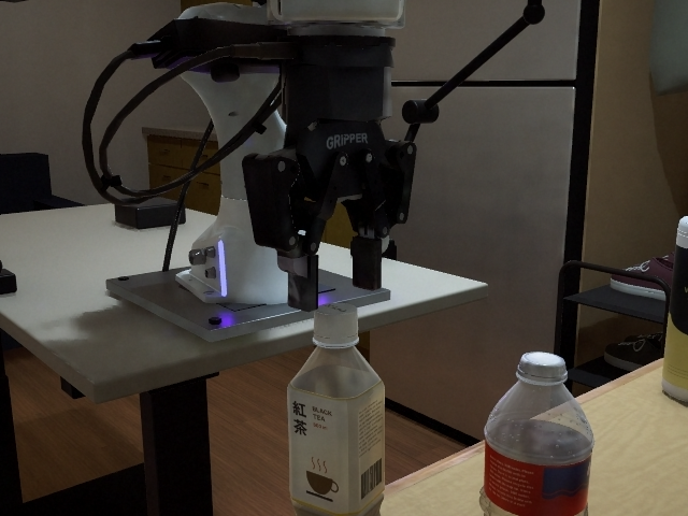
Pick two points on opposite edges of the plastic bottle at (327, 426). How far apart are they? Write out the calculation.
Actual span ≈ 6.9 cm
Endpoints: (288, 426), (384, 426)
Apparent span = 384 − 288 = 96 px
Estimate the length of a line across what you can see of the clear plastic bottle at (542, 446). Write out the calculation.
Actual span ≈ 6.4 cm
Endpoints: (484, 442), (592, 450)
Apparent span = √((592 − 484)² + (450 − 442)²) = 108 px
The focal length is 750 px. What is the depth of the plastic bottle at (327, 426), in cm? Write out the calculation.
Depth = focal length × actual span ÷ apparent span = 750 × 6.9 ÷ 96 = 53.9 cm
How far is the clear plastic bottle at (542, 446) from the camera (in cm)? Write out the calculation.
Depth = focal length × actual span ÷ apparent span = 750 × 6.4 ÷ 108 = 44.4 cm
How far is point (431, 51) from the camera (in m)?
2.247
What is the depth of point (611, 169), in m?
2.075
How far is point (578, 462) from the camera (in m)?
0.448
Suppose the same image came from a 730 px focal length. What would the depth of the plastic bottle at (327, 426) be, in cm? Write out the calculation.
Depth = focal length × actual span ÷ apparent span = 730 × 6.9 ÷ 96 = 52.5 cm
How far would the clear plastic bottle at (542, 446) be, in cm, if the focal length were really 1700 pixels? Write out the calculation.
Depth = focal length × actual span ÷ apparent span = 1700 × 6.4 ÷ 108 = 100.7 cm
